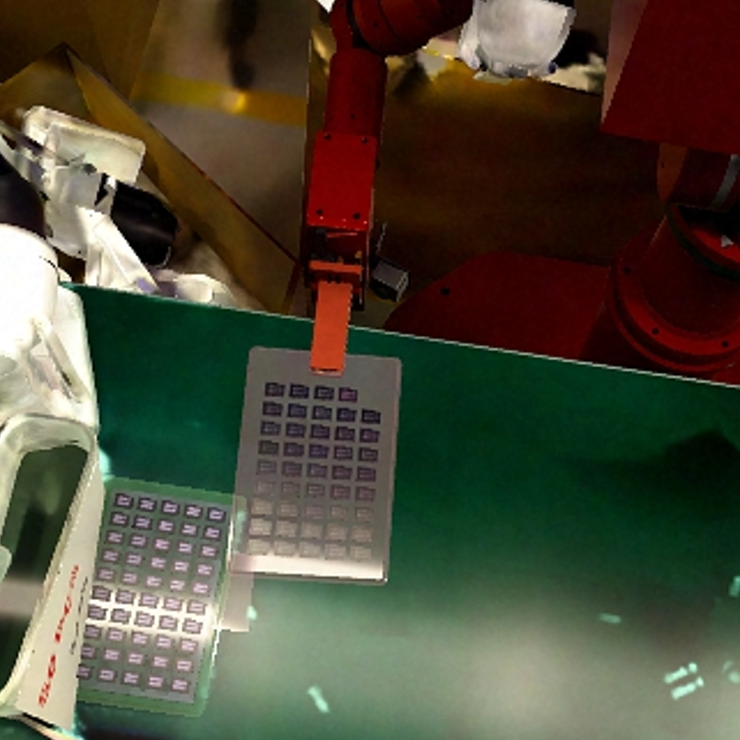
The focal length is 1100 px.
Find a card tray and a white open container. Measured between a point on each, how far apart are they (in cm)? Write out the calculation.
Card tray: pixel (180, 595), depth ≈ 81.5 cm
White open container: pixel (47, 487), depth ≈ 83.8 cm
Gap in the image plane ≈ 13.4 cm
Depth gap = 83.8 − 81.5 = 2.3 cm
Distance = √(gap in the image plane² + depth gap²) = √(13.4² + 2.3²) = 13.6 cm
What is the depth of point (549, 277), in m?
1.499
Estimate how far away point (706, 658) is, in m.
0.850
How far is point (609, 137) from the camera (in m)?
1.284
